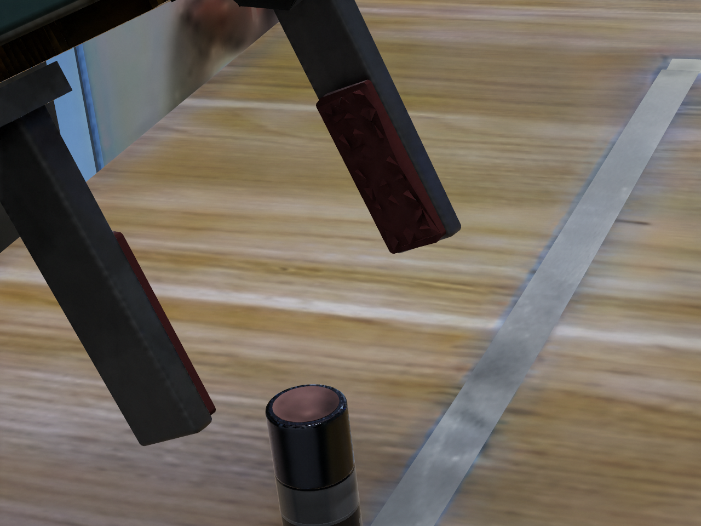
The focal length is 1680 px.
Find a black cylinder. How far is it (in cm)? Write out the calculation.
Position in the image: (299, 460)
Opposite edges: (272, 463), (353, 452)
Apparent size = sqrt((353 - 272)**2 + (463 - 452)**2) = 82 px
Physical size ~ 1.9 cm
Depth = focal length * physical size / apparent size = 1680 * 1.9 / 82 = 38.9 cm
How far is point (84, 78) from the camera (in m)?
2.054
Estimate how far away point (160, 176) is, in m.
0.704
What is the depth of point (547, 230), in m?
0.620
